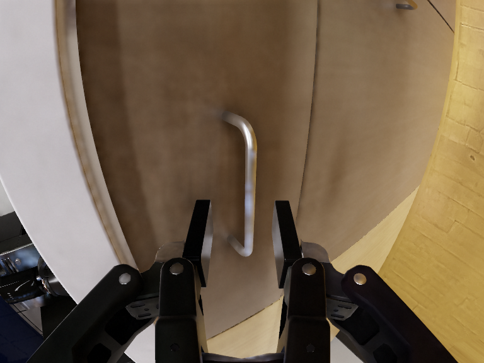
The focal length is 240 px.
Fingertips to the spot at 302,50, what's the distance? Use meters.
The gap is 0.121 m.
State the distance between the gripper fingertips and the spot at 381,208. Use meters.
About 0.396 m straight-line.
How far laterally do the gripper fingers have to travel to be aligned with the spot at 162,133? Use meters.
0.043 m to the left, more or less.
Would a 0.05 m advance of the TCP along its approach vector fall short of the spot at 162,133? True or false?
false
